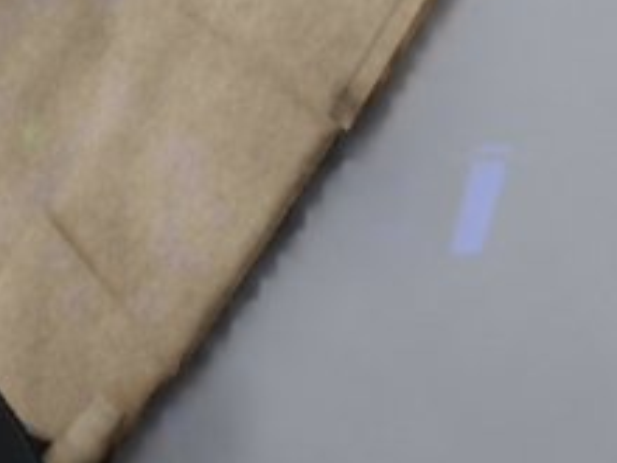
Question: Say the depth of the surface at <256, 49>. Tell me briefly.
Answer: 400 mm, roughly.

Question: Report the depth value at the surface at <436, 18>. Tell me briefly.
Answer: Looks like 371 mm.

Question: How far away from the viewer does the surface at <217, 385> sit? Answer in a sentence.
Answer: Its depth is about 387 mm.

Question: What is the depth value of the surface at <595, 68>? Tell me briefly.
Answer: 334 mm or so.

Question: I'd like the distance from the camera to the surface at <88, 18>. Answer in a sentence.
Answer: That's 462 mm.

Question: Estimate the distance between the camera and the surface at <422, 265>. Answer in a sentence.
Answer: The surface at <422, 265> sits about 352 mm away.

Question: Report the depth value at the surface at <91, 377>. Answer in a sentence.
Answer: The depth is 404 mm.

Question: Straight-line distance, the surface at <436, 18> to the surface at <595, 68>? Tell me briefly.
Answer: 52 mm or so.

